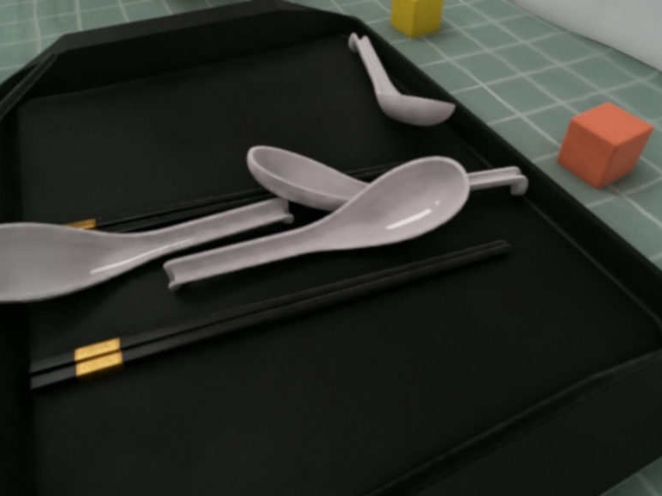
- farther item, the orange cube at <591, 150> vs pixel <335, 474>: the orange cube at <591, 150>
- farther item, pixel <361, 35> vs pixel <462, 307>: pixel <361, 35>
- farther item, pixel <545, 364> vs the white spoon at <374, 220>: the white spoon at <374, 220>
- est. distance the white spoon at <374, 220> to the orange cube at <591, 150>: 13.5 cm
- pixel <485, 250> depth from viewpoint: 25.2 cm
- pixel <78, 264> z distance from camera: 25.2 cm
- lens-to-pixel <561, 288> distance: 23.8 cm
